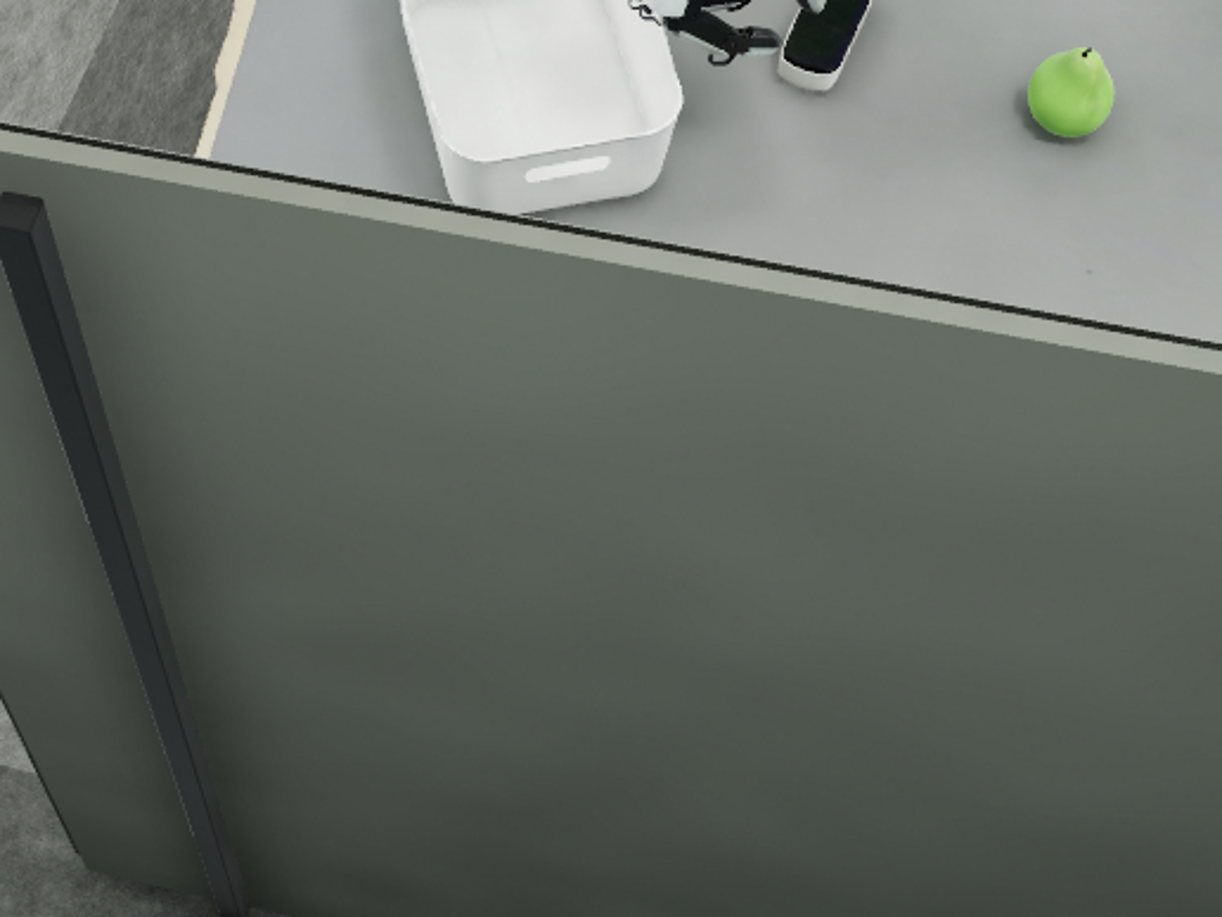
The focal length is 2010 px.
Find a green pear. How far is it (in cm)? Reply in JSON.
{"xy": [1066, 91], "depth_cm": 167.5}
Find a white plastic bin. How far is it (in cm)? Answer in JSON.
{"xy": [541, 34], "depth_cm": 178.4}
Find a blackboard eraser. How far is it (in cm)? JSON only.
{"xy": [834, 31], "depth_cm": 175.2}
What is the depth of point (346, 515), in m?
1.352
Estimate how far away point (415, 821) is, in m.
1.823
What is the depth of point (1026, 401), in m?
1.065
